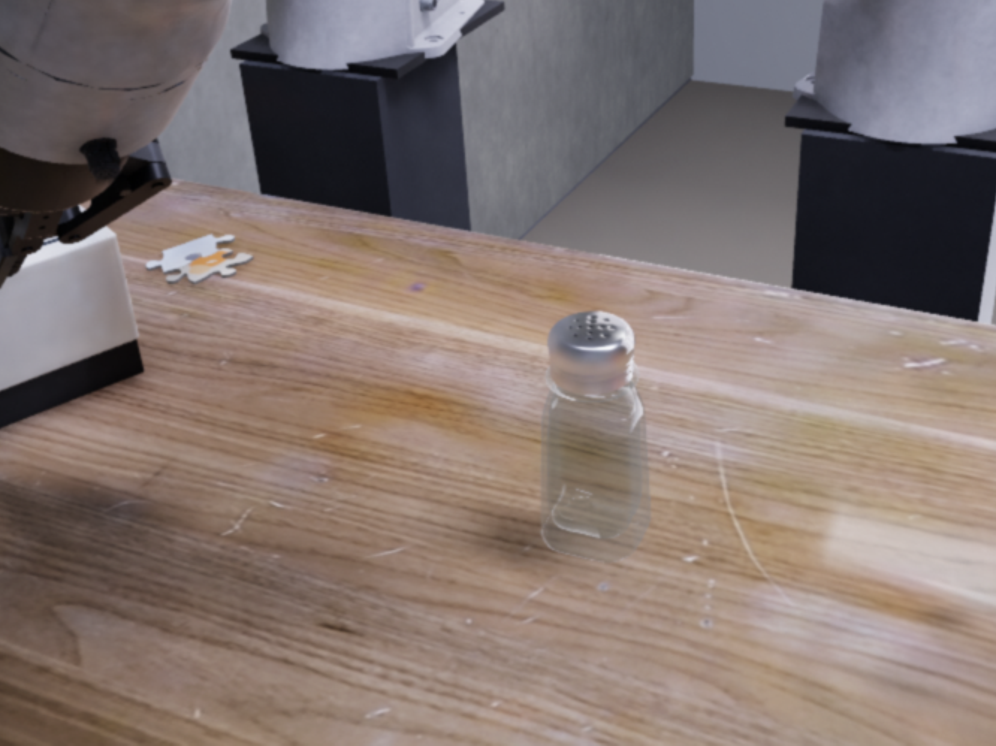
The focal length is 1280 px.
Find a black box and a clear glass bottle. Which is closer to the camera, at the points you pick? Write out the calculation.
Black box: at (90, 374), depth ~ 65.5 cm
Clear glass bottle: at (578, 443), depth ~ 50.4 cm
Comparison: 50.4 < 65.5
Closer: clear glass bottle
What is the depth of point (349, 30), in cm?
107.3
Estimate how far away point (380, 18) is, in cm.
107.7
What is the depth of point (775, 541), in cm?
53.8
